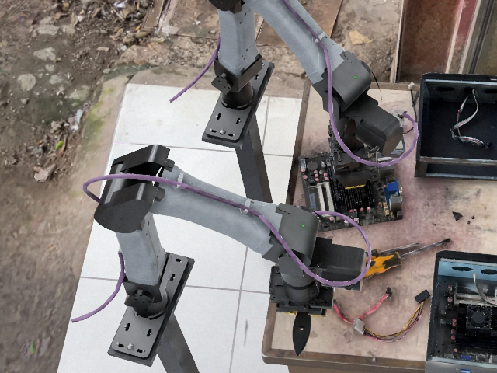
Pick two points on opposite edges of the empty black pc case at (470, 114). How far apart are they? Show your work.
Real span ≈ 20.6 cm
Edges: (467, 179), (472, 74)
Span in pixels = √((472 − 467)² + (179 − 74)²) = 105 px
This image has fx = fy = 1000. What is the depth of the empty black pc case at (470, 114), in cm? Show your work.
Distance = focal length × real span ÷ span in pixels = 1000 × 20.6 ÷ 105 = 196.2 cm
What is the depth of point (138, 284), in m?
1.60
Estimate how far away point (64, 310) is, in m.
2.44
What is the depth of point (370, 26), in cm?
289.2
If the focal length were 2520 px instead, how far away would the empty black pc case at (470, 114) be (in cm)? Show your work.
Distance = focal length × real span ÷ span in pixels = 2520 × 20.6 ÷ 105 = 494.4 cm
